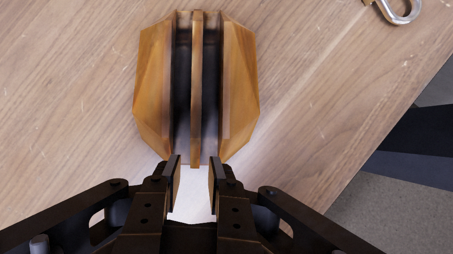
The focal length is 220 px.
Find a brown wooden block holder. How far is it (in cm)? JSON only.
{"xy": [209, 101], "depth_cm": 24.0}
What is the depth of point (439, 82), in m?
0.939
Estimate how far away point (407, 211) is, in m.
1.102
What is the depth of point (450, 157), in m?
0.408
